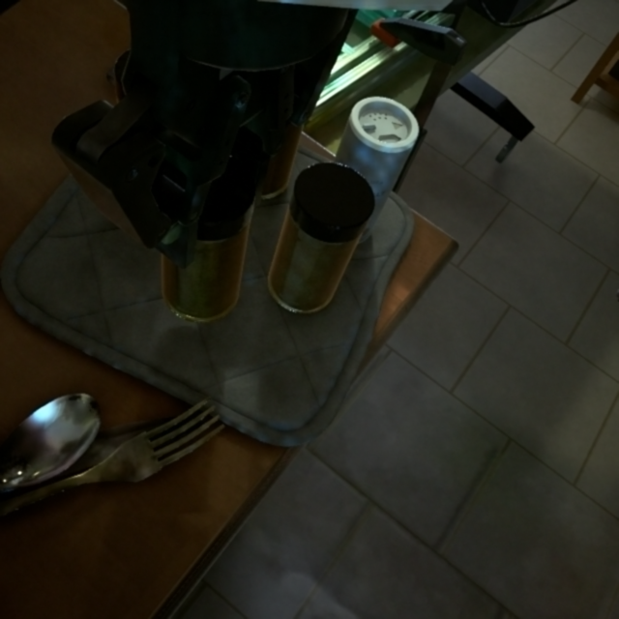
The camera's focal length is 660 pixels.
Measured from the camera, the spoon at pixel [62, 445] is 34cm away.
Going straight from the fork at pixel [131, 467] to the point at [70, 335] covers 8cm.
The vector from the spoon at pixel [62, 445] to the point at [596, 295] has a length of 160cm.
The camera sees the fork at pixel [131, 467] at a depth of 34cm.
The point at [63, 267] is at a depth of 39cm.
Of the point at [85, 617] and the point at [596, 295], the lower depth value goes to the point at [85, 617].
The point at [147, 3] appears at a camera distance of 19cm.
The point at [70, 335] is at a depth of 37cm.
